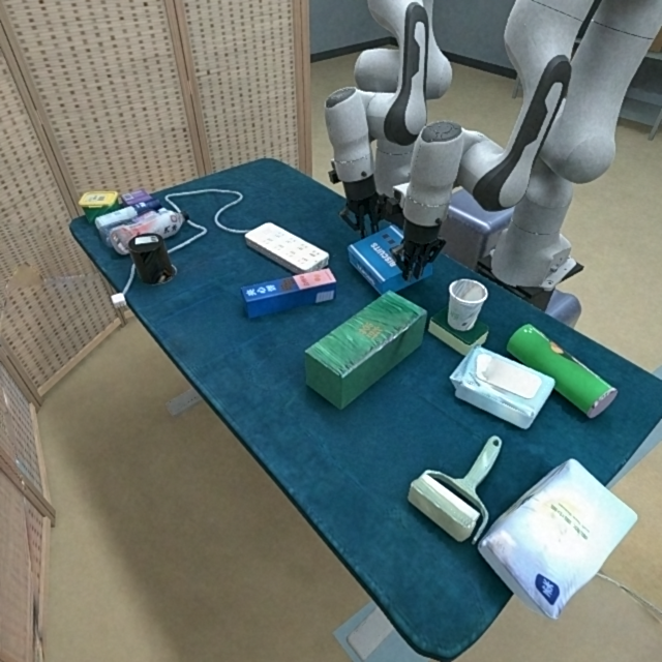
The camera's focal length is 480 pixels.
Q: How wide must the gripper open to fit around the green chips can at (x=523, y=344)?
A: 5.7 centimetres
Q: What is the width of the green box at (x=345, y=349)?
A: 13.1 centimetres
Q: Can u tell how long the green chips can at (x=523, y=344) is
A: 19.0 centimetres
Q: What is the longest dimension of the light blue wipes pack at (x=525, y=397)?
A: 15.9 centimetres
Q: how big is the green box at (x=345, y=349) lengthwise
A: 26.5 centimetres
